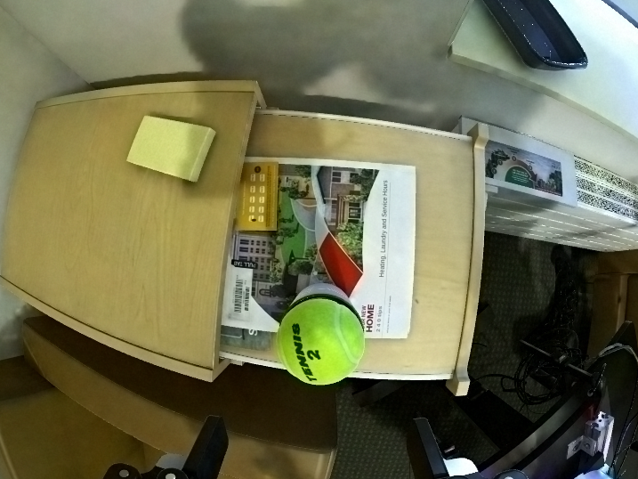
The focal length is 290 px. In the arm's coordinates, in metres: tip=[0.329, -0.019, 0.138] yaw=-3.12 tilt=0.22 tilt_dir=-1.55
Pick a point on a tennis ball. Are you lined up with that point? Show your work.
Tennis ball: pixel (320, 336)
Going straight down, the gripper lands at: (319, 378)
Gap right in the picture: about 0.002 m
Gap up in the picture: about 0.031 m
Picture right, in the arm's axes = (cos(yaw), sin(yaw)) = (cos(-3.12), sin(-3.12)) = (-1.000, -0.022)
Picture up, in the arm's axes = (-sin(yaw), cos(yaw)) = (0.022, -1.000)
Move = gap right * picture right + gap up * picture up = 0.002 * (-1.000, -0.022) + 0.031 * (0.022, -1.000) = (-0.001, -0.031) m
Target = tip + move = (0.329, -0.019) + (-0.001, -0.031) = (0.328, -0.050) m
Distance to move = sqrt((-0.001)^2 + (-0.031)^2) = 0.031 m
Lined up (within 0.02 m)? 0.031 >= 0.02, so no
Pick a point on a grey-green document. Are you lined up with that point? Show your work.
Grey-green document: pixel (255, 337)
Going straight down, the gripper lands at: (319, 378)
Gap right in the picture: about -0.085 m
Gap up in the picture: about -0.021 m (measured in the arm's xy plane; from this camera angle, the point appears above the landing spot)
Picture right, in the arm's axes = (cos(yaw), sin(yaw)) = (cos(-3.12), sin(-3.12)) = (-1.000, -0.022)
Picture up, in the arm's axes = (-sin(yaw), cos(yaw)) = (0.022, -1.000)
Move = gap right * picture right + gap up * picture up = -0.085 * (-1.000, -0.022) + (-0.021) * (0.022, -1.000) = (0.085, 0.023) m
Target = tip + move = (0.329, -0.019) + (0.085, 0.023) = (0.414, 0.004) m
Distance to move = sqrt(0.085^2 + 0.023^2) = 0.088 m
Lined up (within 0.02 m)? 0.088 >= 0.02, so no
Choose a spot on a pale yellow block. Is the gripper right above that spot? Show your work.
Pale yellow block: pixel (185, 142)
Going straight down, the gripper lands at: (319, 378)
Gap right in the picture: about -0.170 m
Gap up in the picture: about 0.221 m
Picture right, in the arm's axes = (cos(yaw), sin(yaw)) = (cos(-3.12), sin(-3.12)) = (-1.000, -0.022)
Picture up, in the arm's axes = (-sin(yaw), cos(yaw)) = (0.022, -1.000)
Move = gap right * picture right + gap up * picture up = -0.170 * (-1.000, -0.022) + 0.221 * (0.022, -1.000) = (0.175, -0.217) m
Target = tip + move = (0.329, -0.019) + (0.175, -0.217) = (0.504, -0.236) m
Distance to move = sqrt(0.175^2 + (-0.217)^2) = 0.279 m
Lined up (within 0.02 m)? 0.279 >= 0.02, so no
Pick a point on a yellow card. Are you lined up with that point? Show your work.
Yellow card: pixel (252, 206)
Going straight down, the gripper lands at: (319, 378)
Gap right in the picture: about -0.090 m
Gap up in the picture: about 0.148 m
Picture right, in the arm's axes = (cos(yaw), sin(yaw)) = (cos(-3.12), sin(-3.12)) = (-1.000, -0.022)
Picture up, in the arm's axes = (-sin(yaw), cos(yaw)) = (0.022, -1.000)
Move = gap right * picture right + gap up * picture up = -0.090 * (-1.000, -0.022) + 0.148 * (0.022, -1.000) = (0.093, -0.146) m
Target = tip + move = (0.329, -0.019) + (0.093, -0.146) = (0.422, -0.165) m
Distance to move = sqrt(0.093^2 + (-0.146)^2) = 0.173 m
Lined up (within 0.02 m)? 0.173 >= 0.02, so no
